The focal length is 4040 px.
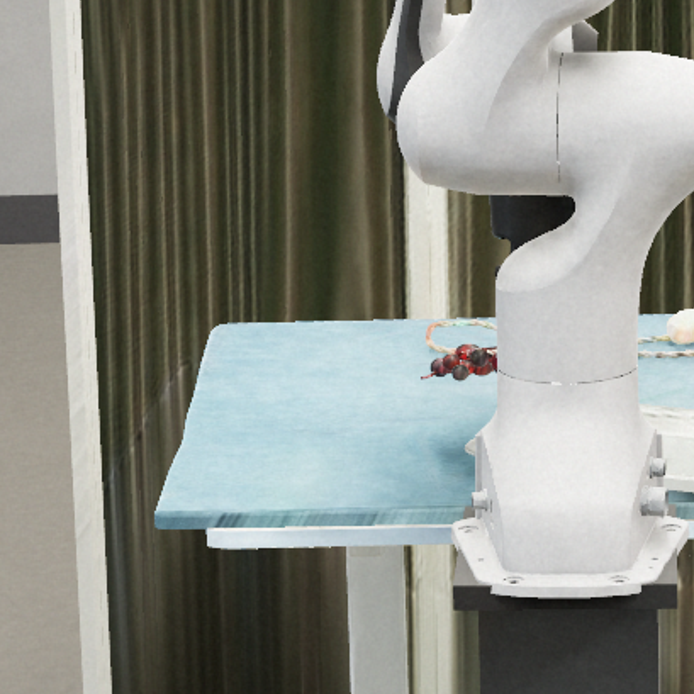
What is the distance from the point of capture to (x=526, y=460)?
3.098m

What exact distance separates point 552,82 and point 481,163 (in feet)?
0.270

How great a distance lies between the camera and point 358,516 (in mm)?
3328

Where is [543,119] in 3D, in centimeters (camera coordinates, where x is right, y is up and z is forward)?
(14.9, 17.2, 306.0)

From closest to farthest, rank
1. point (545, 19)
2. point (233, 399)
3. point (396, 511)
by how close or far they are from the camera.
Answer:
point (545, 19), point (396, 511), point (233, 399)

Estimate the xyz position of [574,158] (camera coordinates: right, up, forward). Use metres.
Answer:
(0.172, 0.143, 3.065)

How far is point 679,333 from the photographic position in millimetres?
3777

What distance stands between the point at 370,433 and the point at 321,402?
11.2 cm

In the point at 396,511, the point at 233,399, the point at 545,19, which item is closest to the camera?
the point at 545,19

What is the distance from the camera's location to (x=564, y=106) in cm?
305.9

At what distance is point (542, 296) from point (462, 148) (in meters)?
0.130

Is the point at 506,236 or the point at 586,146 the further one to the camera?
the point at 506,236

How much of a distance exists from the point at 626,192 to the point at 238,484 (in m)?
0.511

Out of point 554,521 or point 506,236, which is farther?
point 506,236

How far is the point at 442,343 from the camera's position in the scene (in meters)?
3.826

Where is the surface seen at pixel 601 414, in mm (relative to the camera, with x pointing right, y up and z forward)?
(196, -52, 3115)

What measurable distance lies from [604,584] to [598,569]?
2.0 cm

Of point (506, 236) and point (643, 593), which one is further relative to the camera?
point (506, 236)

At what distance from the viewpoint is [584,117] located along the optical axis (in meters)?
3.056

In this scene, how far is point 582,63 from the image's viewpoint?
3.078 m

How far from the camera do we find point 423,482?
3391 mm

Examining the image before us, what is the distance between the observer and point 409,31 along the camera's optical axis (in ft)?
10.754

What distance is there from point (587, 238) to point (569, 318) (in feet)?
0.211
